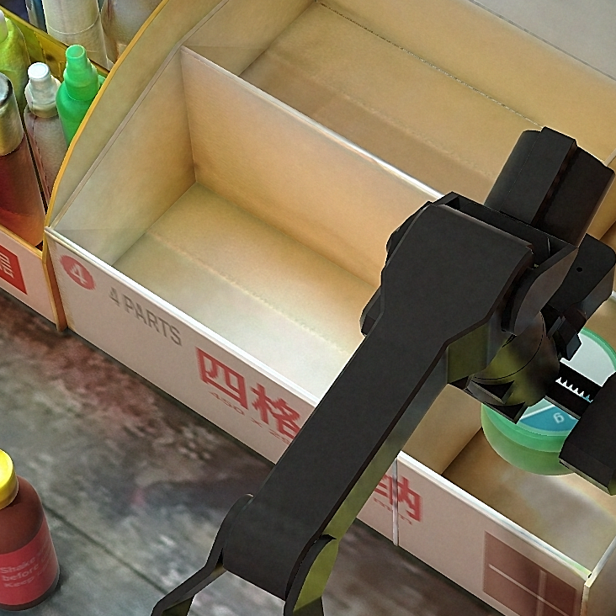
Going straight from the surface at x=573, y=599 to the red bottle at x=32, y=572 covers 0.36 meters.
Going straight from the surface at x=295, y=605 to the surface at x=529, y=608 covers 0.46 meters.
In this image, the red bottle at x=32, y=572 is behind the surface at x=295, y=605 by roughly 0.45 meters.
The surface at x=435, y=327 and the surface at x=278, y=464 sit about 0.11 meters from each other.
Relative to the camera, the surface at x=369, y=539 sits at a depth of 1.56 meters.
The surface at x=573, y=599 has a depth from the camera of 1.44 meters.
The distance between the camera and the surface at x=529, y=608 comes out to 1.49 meters.
